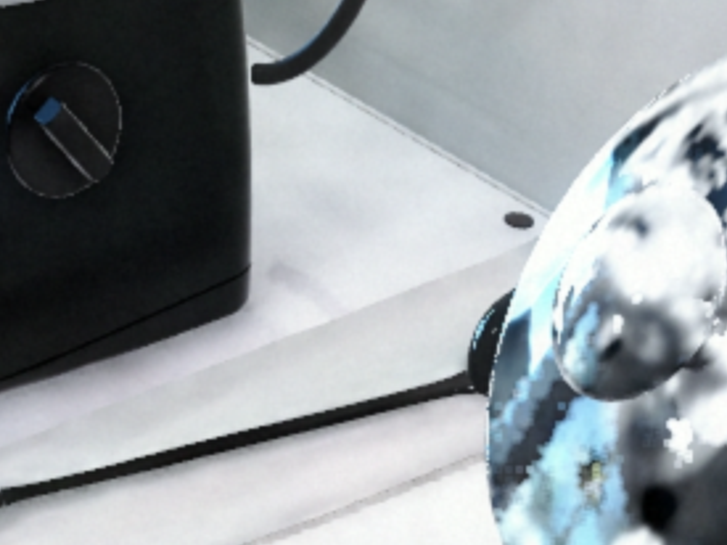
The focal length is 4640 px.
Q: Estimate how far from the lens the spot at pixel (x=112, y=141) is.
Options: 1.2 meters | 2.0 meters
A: 1.2 meters
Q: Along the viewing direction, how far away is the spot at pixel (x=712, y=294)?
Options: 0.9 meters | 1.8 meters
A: 0.9 meters
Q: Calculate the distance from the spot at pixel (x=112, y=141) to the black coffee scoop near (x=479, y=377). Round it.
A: 0.1 meters
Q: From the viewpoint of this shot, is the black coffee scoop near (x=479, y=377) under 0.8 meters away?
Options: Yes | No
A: No
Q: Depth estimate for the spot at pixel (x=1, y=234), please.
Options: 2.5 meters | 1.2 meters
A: 1.2 meters
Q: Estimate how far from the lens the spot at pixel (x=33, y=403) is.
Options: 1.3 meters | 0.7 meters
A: 1.3 meters
